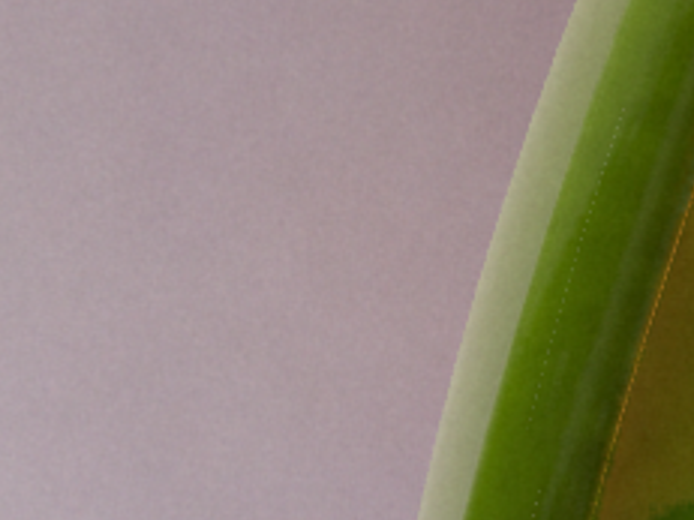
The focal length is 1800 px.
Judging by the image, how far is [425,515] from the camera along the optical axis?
63mm

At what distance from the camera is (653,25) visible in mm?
52

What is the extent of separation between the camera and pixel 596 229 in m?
0.053

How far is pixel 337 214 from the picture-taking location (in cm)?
71.0

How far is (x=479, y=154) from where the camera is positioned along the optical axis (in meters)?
0.723

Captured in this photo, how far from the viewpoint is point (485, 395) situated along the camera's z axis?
0.185 feet

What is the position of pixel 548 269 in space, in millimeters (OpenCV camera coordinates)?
(6, 0, 54)

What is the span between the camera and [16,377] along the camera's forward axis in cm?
68.0

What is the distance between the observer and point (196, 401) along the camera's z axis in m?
0.692

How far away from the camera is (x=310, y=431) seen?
700mm
